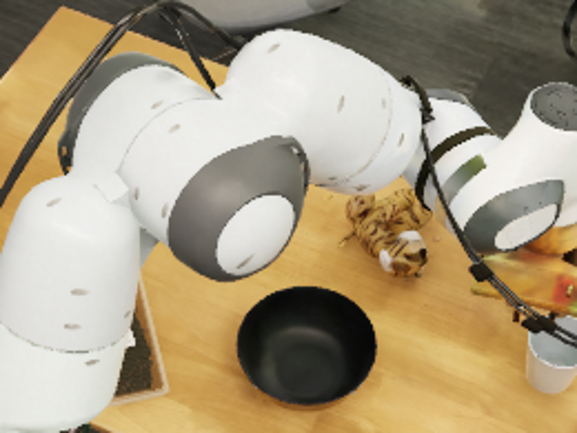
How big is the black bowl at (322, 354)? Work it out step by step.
Actual span ≈ 16.3 cm
Edge pixels: (259, 393), (352, 300)
Span in pixels = √((352 − 259)² + (393 − 300)²) = 132 px
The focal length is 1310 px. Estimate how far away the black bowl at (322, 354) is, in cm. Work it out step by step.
Distance from the camera = focal length × actual span ÷ span in pixels = 1310 × 16.3 ÷ 132 = 161.8 cm
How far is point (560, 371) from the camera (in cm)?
155.4
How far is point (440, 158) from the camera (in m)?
1.258
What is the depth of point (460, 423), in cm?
160.1
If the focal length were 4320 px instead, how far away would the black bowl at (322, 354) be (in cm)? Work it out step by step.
Distance from the camera = focal length × actual span ÷ span in pixels = 4320 × 16.3 ÷ 132 = 533.5 cm
